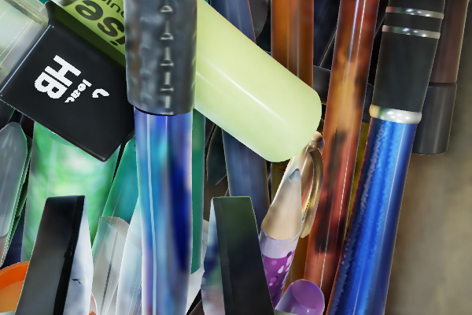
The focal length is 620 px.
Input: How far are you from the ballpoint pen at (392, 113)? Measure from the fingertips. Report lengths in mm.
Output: About 54 millimeters.
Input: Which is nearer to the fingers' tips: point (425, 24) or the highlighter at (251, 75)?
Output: The highlighter at (251, 75).
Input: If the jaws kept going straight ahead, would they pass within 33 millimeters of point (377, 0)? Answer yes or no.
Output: No.
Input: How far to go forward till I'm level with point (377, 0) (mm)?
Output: About 37 millimeters.
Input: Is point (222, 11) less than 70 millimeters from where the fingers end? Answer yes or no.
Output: Yes.
